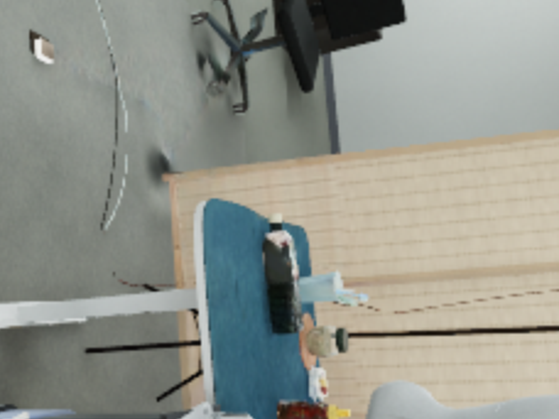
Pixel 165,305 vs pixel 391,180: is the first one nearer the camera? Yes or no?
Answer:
Yes
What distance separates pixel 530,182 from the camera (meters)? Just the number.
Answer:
2.25
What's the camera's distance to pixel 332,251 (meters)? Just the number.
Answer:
2.45
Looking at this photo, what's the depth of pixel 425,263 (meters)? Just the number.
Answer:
2.34
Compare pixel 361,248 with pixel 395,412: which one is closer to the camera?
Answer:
pixel 395,412
